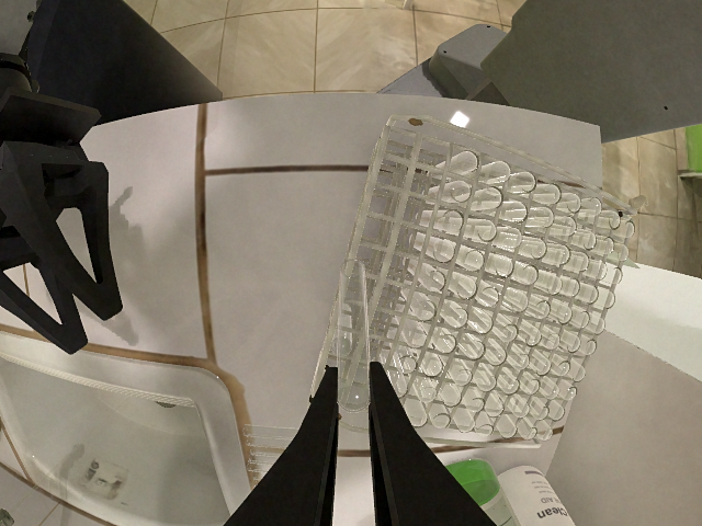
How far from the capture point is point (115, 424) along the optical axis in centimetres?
49.7

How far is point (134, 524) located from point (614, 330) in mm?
664

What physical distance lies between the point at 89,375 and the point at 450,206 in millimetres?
372

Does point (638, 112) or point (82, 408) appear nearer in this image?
point (638, 112)

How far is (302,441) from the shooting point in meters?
0.067

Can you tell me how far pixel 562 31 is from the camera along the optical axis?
0.223m

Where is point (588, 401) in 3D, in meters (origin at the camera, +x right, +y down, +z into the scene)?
(0.231, 0.135, 0.242)

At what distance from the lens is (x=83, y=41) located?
34.6 centimetres

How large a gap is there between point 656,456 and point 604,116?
0.329 metres

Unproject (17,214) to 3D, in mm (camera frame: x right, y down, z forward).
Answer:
(-131, -19, 80)

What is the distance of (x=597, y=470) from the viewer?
204mm

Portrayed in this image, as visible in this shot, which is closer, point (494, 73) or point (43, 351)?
point (43, 351)

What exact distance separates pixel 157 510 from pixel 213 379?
1.144 ft

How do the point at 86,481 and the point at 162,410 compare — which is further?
the point at 162,410

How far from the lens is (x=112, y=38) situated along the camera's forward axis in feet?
1.379

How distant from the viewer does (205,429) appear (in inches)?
10.35

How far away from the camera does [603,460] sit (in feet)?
0.653
